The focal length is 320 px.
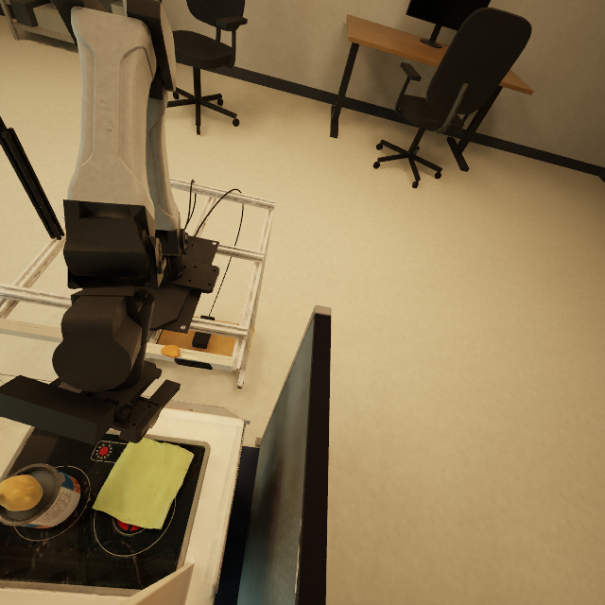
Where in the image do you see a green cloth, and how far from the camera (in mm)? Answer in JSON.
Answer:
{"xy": [155, 481], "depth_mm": 482}

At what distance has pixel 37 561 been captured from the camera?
41.1cm

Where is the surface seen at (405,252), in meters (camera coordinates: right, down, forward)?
(0.675, -0.326, 2.083)

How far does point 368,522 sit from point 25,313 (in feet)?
5.133

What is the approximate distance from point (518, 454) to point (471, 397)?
0.928 feet

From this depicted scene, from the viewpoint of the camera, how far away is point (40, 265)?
0.649 meters

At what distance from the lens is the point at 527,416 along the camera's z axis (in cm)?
151.7

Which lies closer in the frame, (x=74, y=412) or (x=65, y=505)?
(x=74, y=412)

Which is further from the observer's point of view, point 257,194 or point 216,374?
point 257,194

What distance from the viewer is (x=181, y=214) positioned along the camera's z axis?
185.9 centimetres

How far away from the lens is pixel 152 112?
0.401 metres

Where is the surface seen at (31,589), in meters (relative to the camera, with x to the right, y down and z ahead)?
(-0.340, 0.360, 0.397)

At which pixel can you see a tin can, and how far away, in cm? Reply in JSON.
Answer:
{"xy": [65, 509], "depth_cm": 42.6}

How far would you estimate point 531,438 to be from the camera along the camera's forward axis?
1.450 metres

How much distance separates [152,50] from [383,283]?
1.668m

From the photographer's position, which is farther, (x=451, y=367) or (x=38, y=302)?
(x=451, y=367)

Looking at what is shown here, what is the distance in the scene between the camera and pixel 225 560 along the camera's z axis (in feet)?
3.178

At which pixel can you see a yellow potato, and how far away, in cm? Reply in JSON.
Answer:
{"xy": [11, 492], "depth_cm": 36.1}

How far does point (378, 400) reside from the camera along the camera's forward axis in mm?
1404

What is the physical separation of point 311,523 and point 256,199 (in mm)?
779
